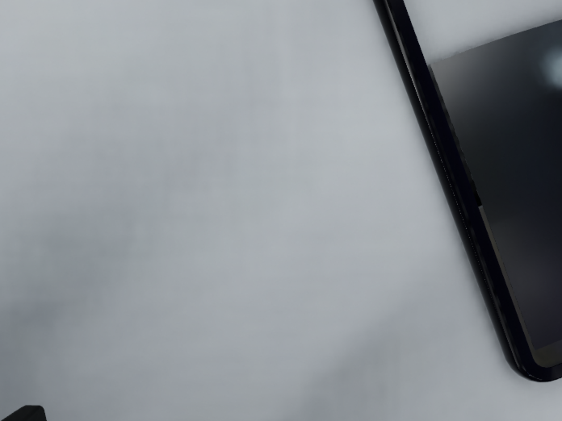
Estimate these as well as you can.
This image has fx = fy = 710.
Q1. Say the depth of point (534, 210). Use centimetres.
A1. 18.9 centimetres

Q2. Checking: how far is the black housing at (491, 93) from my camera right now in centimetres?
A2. 18.4 centimetres

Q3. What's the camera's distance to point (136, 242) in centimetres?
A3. 19.2 centimetres

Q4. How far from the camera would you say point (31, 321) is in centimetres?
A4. 19.3 centimetres

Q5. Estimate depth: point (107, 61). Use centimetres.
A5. 18.4 centimetres

